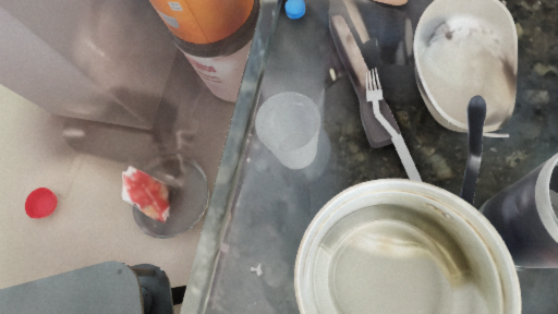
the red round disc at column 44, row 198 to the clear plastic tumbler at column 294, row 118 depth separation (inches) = 38
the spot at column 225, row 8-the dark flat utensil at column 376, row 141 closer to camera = dark flat utensil at column 376, row 141
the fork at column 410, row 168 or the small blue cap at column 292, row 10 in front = fork
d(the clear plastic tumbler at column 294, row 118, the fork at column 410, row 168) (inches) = 6
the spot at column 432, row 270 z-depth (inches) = 17
